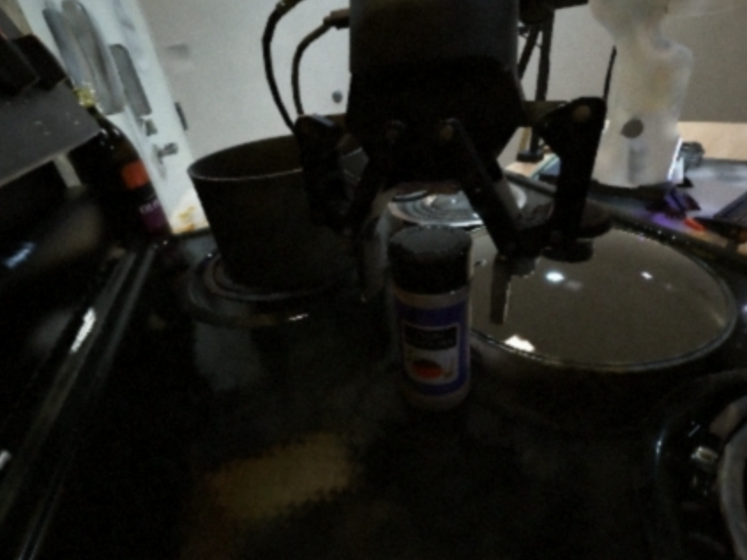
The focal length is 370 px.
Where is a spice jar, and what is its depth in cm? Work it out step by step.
Pixel: (431, 338)
Endpoints: (399, 347), (469, 341)
Span in pixels = √((469 − 399)² + (347 − 341)²) = 70 px
True span ≈ 4.0 cm
Distance from the camera = focal length × true span ÷ span in pixels = 370 × 4.0 ÷ 70 = 21.1 cm
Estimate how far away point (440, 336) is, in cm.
20.1
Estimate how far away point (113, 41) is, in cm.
106.3
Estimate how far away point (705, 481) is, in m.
0.182
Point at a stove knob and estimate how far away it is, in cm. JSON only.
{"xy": [9, 71], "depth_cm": 29.8}
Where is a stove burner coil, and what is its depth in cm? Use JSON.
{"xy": [721, 470], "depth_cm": 17.4}
